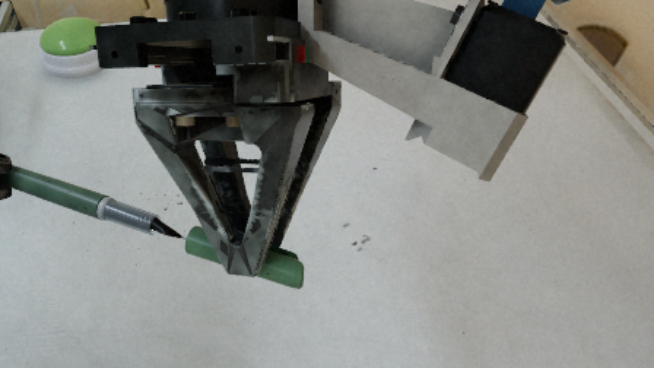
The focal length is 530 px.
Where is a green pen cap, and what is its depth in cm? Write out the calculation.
Location: (285, 266)
Opposite edges: (264, 260), (303, 273)
Size in the image = √((303 - 264)² + (273 - 260)²) = 41 px
True size ≈ 1.8 cm
Depth = focal length · true size / size in the image = 530 · 1.8 / 41 = 23.3 cm
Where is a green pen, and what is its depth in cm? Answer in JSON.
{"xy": [41, 184], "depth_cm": 25.9}
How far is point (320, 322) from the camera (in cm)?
39.9
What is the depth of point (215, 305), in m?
0.41
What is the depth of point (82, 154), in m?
0.53
